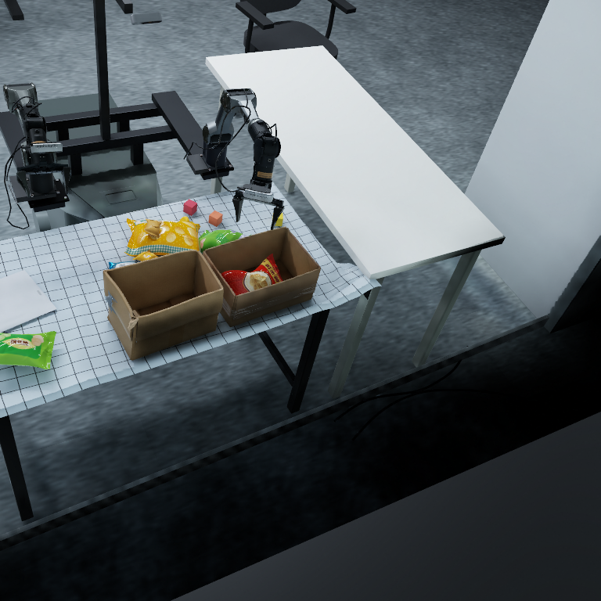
Operator: between the spot at pixel (241, 327) and the spot at pixel (335, 461) which is further from camera
Robot: the spot at pixel (335, 461)
Operator: For the spot at pixel (309, 133) and the brown cardboard box @ (189, 303), whose distance to the camera is larger?
Robot: the spot at pixel (309, 133)
Operator: how far apart the brown cardboard box @ (189, 303) and the spot at pixel (80, 408)
Measure in feet.
Robot: 3 feet
Operator: If I'm looking through this camera, how far away is the green snack bag @ (36, 349), in feet?
Robot: 6 feet
Operator: Pick the farther one: the spot at pixel (61, 366) or the spot at pixel (504, 343).
Robot: the spot at pixel (504, 343)
Operator: The spot at pixel (80, 408) — depth, in feet?
Robot: 9 feet
Operator: How far into the scene is the spot at pixel (402, 296), counting from the camera, in feet?
Robot: 11 feet
Operator: What is the distance between the spot at pixel (504, 343) and the green snack bag @ (36, 349), measured point to point, in feet?
Robot: 7 feet
